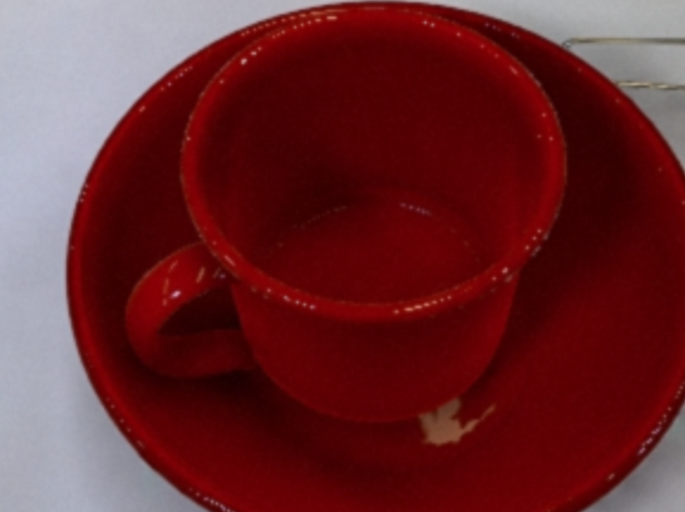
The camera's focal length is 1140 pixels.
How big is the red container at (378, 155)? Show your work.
Real span ≈ 10.8 cm
Opposite edges: (295, 397), (425, 14)
Span in the image = √((425 − 295)² + (397 − 14)²) = 404 px
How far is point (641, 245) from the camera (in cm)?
30.4
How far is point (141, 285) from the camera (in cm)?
28.3
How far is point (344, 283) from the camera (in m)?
0.34
